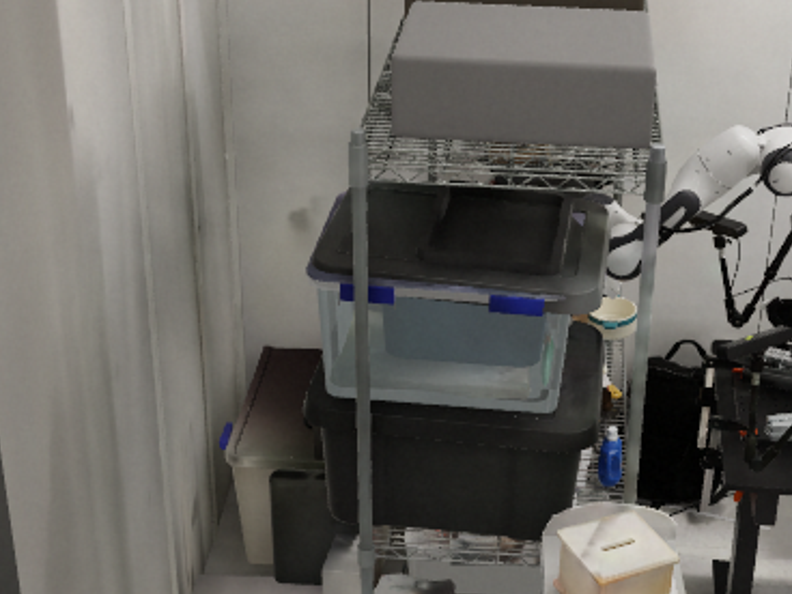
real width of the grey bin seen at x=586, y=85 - 0.45 m
